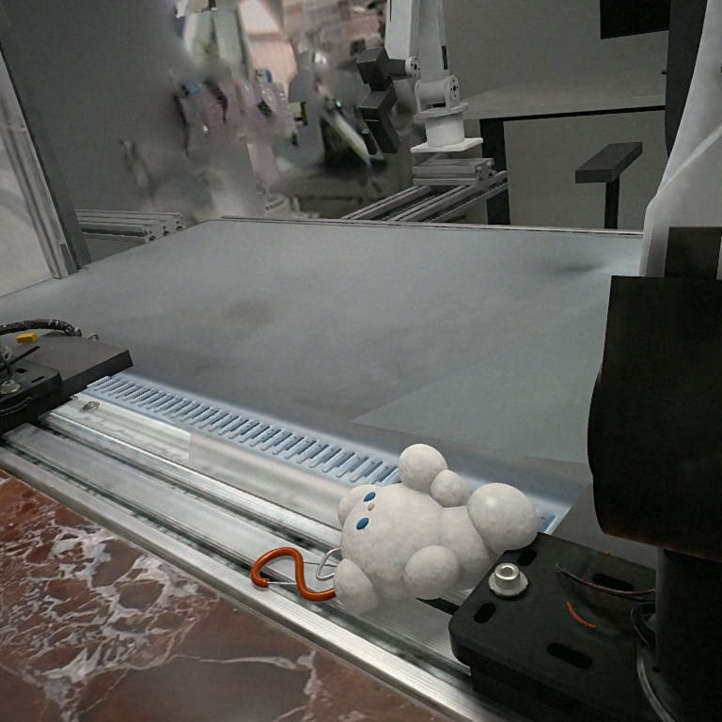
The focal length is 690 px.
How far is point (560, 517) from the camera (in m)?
0.345
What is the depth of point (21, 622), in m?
0.344
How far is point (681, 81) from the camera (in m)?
1.510
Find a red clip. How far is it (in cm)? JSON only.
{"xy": [257, 565], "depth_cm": 34.6}
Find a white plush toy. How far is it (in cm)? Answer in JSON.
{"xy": [391, 557], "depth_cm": 29.6}
